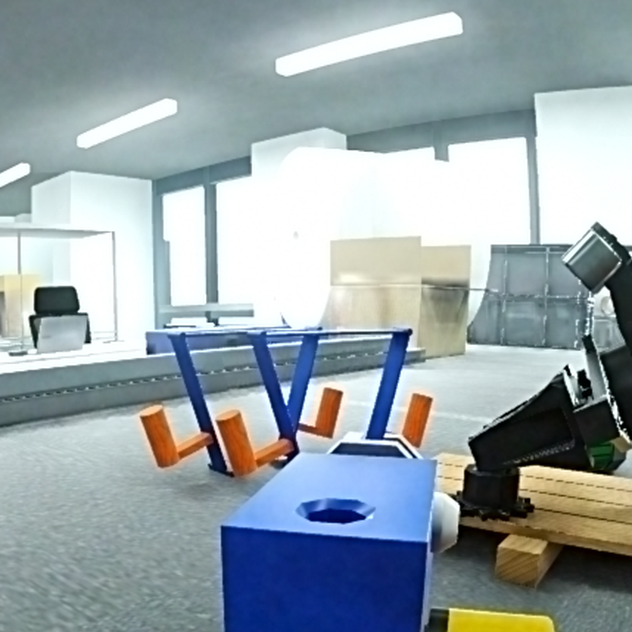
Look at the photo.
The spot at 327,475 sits 0.209 metres from the camera.
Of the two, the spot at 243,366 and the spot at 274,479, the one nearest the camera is the spot at 274,479.
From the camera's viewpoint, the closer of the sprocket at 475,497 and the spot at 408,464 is the spot at 408,464.
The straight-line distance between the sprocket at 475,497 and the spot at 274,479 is 0.216 metres.
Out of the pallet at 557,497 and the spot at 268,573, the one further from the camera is the pallet at 557,497.
